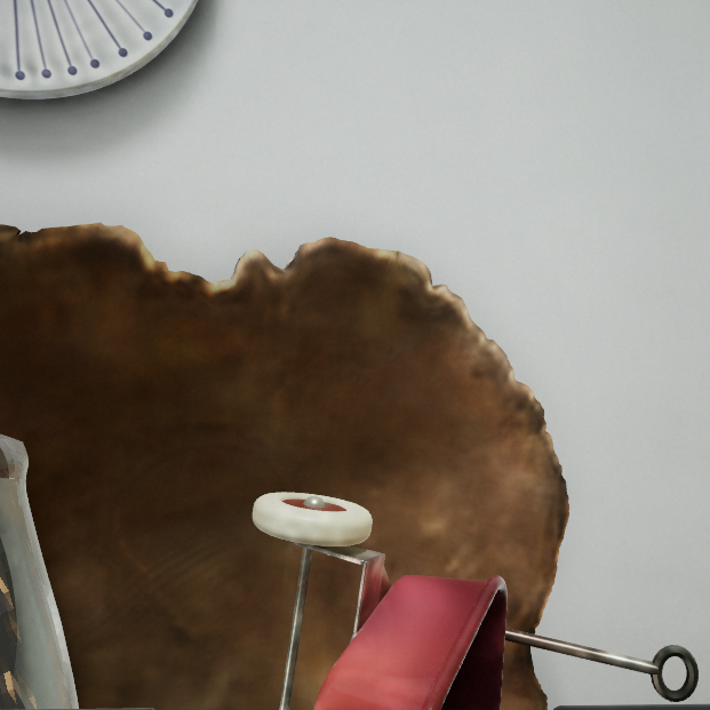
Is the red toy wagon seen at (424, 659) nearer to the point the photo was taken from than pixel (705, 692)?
Yes

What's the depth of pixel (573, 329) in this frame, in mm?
Around 242 mm.

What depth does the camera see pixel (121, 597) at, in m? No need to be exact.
Estimated at 0.19 m.

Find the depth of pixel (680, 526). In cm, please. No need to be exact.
Close to 27 cm.

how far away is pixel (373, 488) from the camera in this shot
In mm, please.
That's 199 mm.

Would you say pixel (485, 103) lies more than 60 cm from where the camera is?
No

